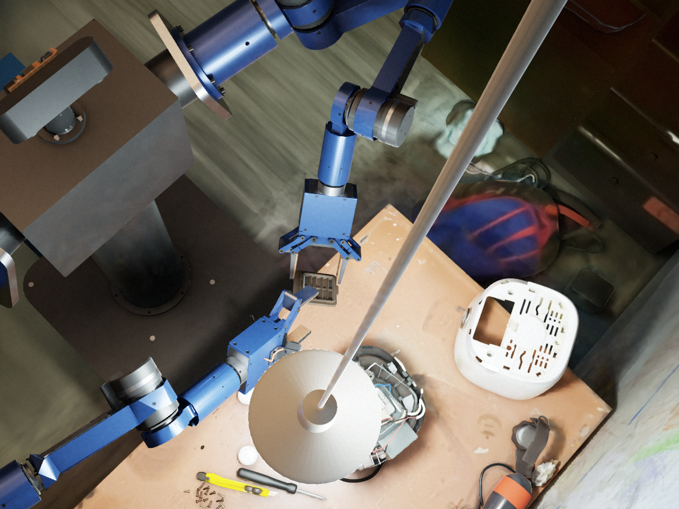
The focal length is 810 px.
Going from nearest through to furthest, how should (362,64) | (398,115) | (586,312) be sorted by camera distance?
(398,115) → (586,312) → (362,64)

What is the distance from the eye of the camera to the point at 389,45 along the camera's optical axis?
2.625 metres

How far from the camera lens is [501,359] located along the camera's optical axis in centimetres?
153.4

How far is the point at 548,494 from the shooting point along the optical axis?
159.9 centimetres

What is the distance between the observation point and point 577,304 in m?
2.408

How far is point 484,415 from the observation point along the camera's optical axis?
163.4 cm

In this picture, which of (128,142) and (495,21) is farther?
(495,21)

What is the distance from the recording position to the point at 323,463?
92.6cm

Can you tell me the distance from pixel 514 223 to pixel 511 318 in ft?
2.632

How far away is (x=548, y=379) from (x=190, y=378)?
843mm

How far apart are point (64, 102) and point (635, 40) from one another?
1549 millimetres

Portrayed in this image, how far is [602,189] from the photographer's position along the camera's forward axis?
2411 millimetres

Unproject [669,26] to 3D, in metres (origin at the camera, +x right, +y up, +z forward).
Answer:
(0.722, 0.499, 1.769)

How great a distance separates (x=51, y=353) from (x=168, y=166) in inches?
46.10

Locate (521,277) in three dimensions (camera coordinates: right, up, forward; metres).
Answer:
(0.538, -0.068, 2.392)

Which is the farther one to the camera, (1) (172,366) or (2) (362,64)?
(2) (362,64)

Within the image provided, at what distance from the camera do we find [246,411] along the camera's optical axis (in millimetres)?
1599
